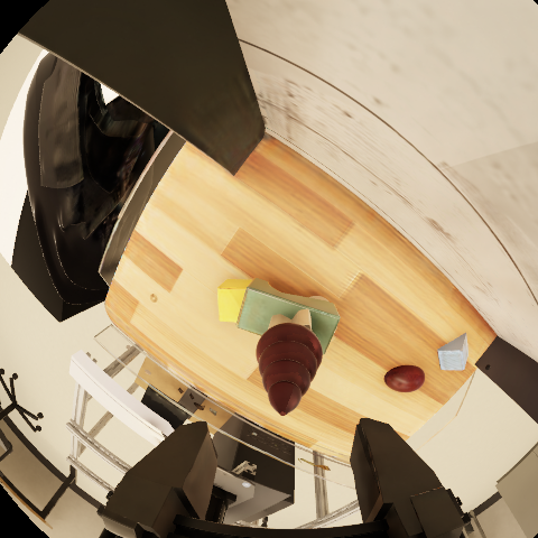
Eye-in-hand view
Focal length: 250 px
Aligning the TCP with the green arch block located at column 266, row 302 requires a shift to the left.
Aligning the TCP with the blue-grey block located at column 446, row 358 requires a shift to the right.
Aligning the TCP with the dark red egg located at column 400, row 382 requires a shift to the right.
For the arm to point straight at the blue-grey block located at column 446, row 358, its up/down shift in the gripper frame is 5.0cm down.
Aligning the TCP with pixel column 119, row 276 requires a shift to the left.
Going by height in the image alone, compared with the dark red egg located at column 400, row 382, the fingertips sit lower.
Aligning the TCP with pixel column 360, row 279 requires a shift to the right.
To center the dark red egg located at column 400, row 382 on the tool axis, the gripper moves 11.0cm right and 6.9cm down.
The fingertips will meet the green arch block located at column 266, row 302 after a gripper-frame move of 1.3cm left, 3.1cm up and 8.2cm forward.
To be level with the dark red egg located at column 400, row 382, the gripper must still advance 12.7cm.
